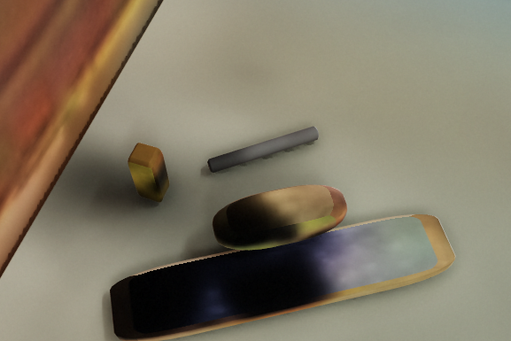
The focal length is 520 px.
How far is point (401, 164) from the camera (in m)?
0.358
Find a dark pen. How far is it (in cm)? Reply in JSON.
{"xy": [289, 143], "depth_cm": 35.6}
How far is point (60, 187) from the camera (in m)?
0.353
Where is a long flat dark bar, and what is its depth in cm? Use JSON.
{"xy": [308, 259], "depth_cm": 31.5}
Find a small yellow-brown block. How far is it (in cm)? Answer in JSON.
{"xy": [150, 183], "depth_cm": 32.3}
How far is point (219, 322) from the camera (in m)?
0.299
